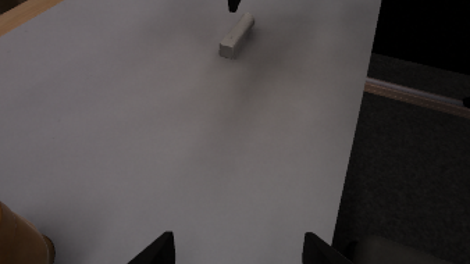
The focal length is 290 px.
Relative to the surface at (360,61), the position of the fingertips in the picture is lower.
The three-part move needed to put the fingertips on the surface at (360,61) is 171 mm right, 25 mm up and 327 mm forward.
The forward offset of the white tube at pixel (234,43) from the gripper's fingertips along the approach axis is 322 mm.
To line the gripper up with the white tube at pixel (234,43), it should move 2 mm left and 48 mm up.
